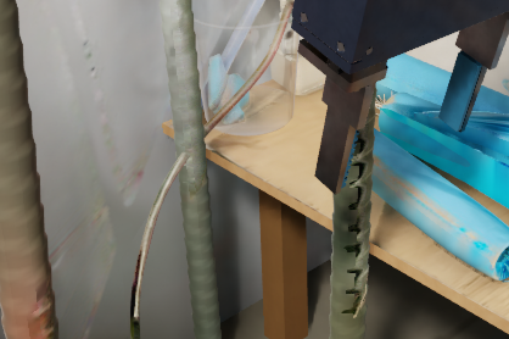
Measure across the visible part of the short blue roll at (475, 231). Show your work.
Real size ≈ 3.7 cm
Edges: (456, 257), (490, 212)
Size in pixels = √((490 − 456)² + (257 − 212)²) = 56 px
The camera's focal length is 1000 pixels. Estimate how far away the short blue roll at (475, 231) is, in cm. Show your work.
Depth = focal length × real size / size in pixels = 1000 × 3.7 / 56 = 66.1 cm
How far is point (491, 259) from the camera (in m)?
0.62
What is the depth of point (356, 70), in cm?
44.8
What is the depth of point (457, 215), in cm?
65.2
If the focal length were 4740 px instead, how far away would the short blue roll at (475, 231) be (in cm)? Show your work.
Depth = focal length × real size / size in pixels = 4740 × 3.7 / 56 = 313.2 cm
